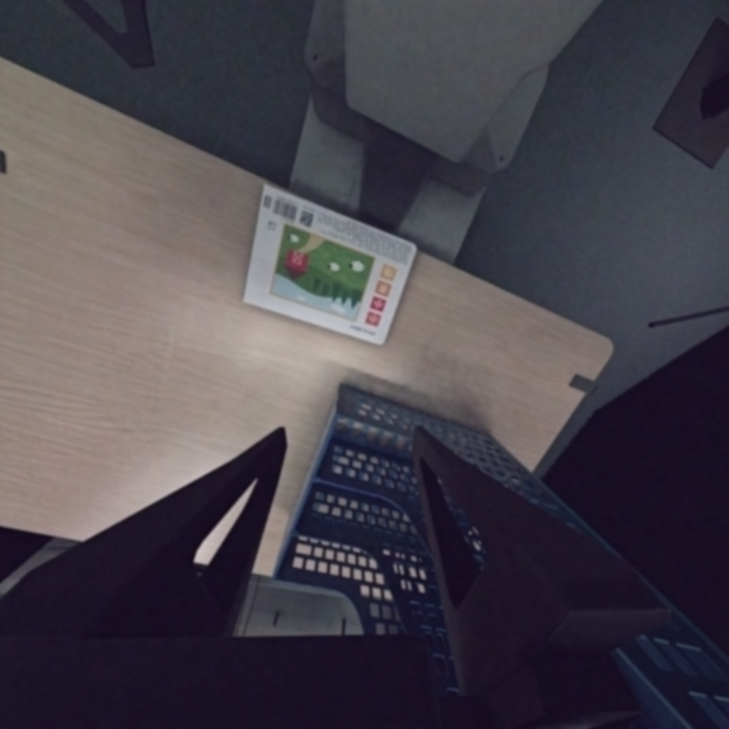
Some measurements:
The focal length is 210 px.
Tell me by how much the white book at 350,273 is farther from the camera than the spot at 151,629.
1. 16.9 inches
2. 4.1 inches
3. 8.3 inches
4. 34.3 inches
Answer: 3. 8.3 inches
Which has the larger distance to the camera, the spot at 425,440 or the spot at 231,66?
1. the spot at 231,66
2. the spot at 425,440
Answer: 1. the spot at 231,66
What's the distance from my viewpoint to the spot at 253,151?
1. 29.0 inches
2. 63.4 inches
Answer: 1. 29.0 inches
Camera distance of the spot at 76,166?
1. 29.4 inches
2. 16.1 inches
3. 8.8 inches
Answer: 3. 8.8 inches
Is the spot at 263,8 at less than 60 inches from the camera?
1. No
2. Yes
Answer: 2. Yes
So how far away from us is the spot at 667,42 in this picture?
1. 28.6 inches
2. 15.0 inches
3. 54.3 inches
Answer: 1. 28.6 inches
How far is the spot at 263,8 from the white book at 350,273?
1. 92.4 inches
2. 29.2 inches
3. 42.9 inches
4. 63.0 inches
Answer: 3. 42.9 inches
